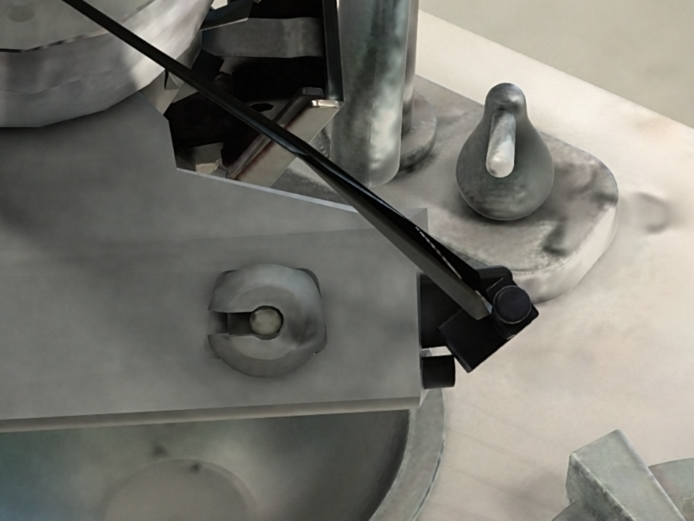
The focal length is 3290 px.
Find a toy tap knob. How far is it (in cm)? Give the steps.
Position in the image: (506, 142)
Edges: (481, 118), (524, 216)
Size in the image = √((524 - 481)² + (216 - 118)²) = 107 px
Actual size ≈ 3.4 cm
Depth = focal length × actual size / size in the image = 3290 × 3.4 / 107 = 104.5 cm
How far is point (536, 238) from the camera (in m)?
1.004
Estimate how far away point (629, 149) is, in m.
1.052
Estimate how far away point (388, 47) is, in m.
0.895
